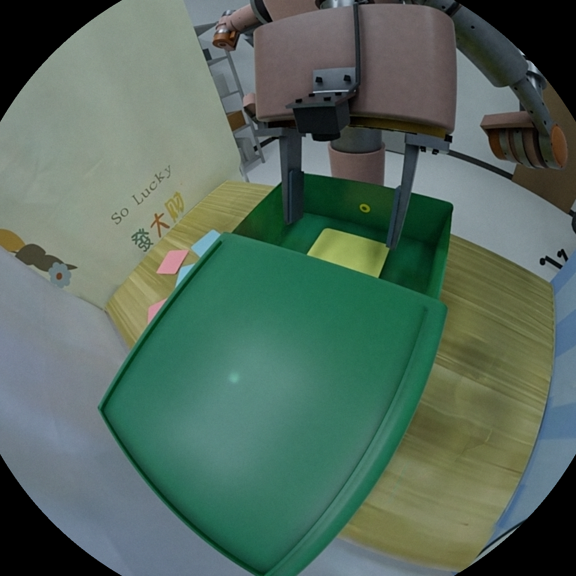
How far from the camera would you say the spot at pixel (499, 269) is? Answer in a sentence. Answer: The spot at pixel (499, 269) appears at a camera distance of 325 mm.
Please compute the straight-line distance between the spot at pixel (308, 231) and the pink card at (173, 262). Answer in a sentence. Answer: The Euclidean distance from the spot at pixel (308, 231) to the pink card at (173, 262) measures 417 mm.
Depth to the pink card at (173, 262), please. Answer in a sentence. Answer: From the viewpoint of this photo, the pink card at (173, 262) is 532 mm away.
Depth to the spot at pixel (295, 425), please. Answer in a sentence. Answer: Seen from the camera, the spot at pixel (295, 425) lies at a depth of 96 mm.
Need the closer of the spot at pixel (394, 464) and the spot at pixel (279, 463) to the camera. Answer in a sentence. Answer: Looking at the spot at pixel (394, 464) and the spot at pixel (279, 463), the camera sits closer to the spot at pixel (279, 463).
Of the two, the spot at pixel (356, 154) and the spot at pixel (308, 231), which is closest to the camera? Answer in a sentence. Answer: Between the spot at pixel (356, 154) and the spot at pixel (308, 231), the one closer to the camera is the spot at pixel (308, 231).
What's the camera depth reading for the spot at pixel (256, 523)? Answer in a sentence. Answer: The z-distance from the camera to the spot at pixel (256, 523) is 68 mm.
